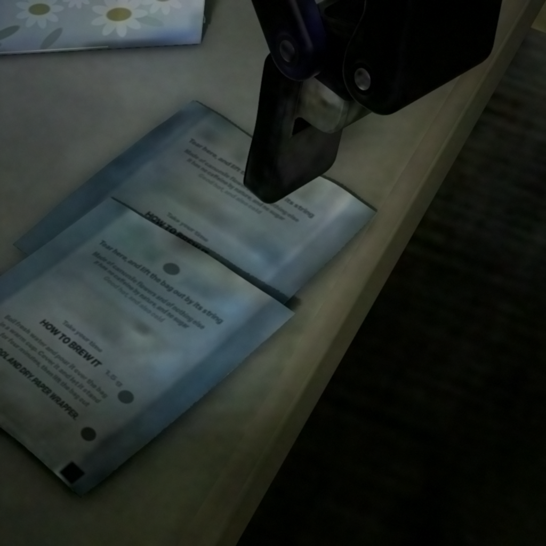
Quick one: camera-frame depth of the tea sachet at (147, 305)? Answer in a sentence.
It's 38.6 cm away.
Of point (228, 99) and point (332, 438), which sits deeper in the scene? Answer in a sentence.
Point (332, 438) is the more distant one.
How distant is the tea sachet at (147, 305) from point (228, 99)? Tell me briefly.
Somewhere around 9.4 cm.
